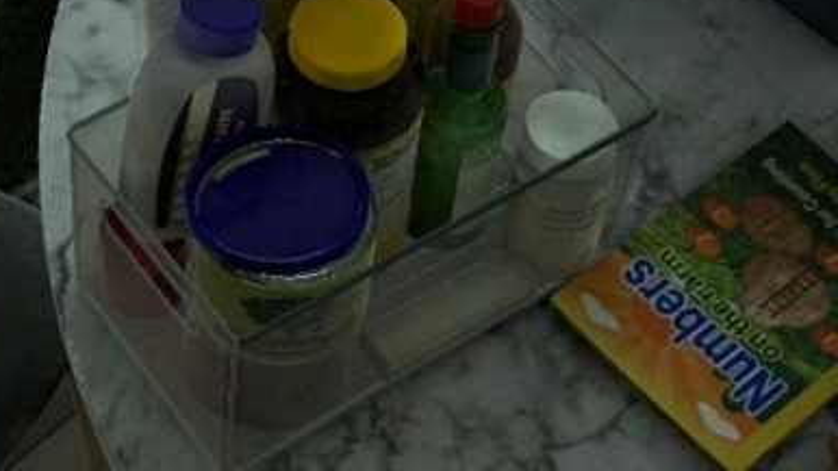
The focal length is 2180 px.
**Question:** Could you tell me whether the blue-lidded container at (302, 231) would fit into a gap 2.1 inches wide?
**Answer:** no

**Question:** Along the viewing direction, how far away is the yellow green rectangular slab at (724, 278), in inches? Roughly is fine. Write numbers in words.
**Answer:** forty-five inches

**Question:** The blue-lidded container at (302, 231) is how far from the camera, in inches? Roughly is fine. Write numbers in words.
**Answer:** thirty-nine inches

